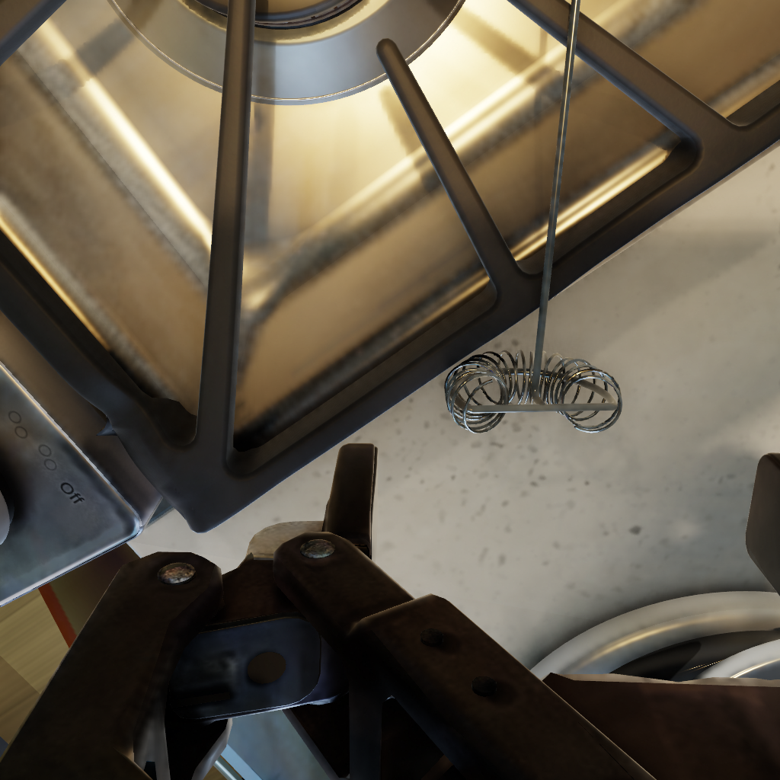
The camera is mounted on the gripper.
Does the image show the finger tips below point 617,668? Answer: no
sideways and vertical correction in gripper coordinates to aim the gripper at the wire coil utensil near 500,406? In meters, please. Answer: left by 0.003 m and down by 0.011 m
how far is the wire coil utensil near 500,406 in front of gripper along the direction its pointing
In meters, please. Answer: 0.068 m
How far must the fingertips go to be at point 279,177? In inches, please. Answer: 7.1 in
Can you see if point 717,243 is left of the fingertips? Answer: no
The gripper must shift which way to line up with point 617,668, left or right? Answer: right
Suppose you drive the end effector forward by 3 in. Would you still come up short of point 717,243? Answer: yes
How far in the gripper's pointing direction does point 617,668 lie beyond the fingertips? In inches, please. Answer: 4.3 in
